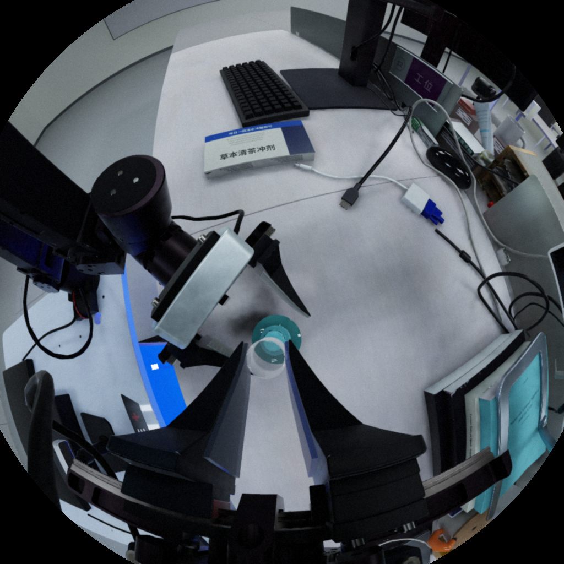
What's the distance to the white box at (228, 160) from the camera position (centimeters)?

30.9

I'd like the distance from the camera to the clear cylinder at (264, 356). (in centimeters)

9.9

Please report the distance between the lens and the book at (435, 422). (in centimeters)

20.8

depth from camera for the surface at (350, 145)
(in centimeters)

34.0

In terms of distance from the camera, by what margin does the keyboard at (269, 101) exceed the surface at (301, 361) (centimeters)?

25.8

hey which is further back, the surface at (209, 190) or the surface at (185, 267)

surface at (209, 190)

